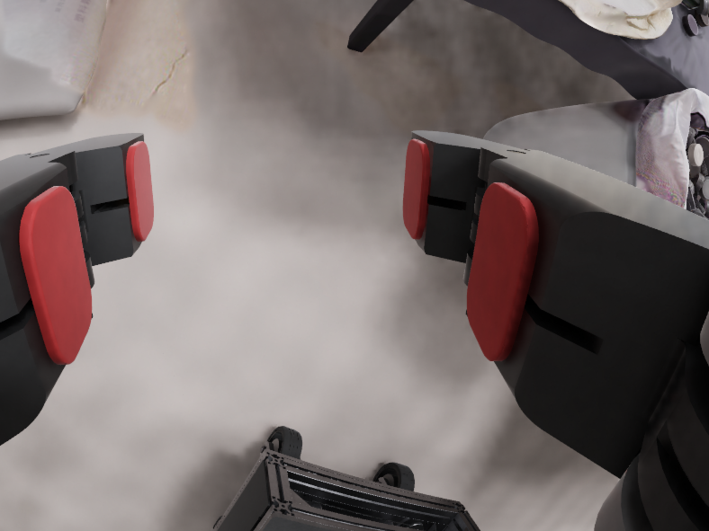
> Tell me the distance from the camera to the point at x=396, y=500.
Around 77.1 centimetres.
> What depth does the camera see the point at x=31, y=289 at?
Around 5.6 centimetres.
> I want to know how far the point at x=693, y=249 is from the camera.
Around 4.6 centimetres.
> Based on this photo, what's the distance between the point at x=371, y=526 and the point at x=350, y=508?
Around 16.5 centimetres.
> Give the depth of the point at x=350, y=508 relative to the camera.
Around 79.3 centimetres.
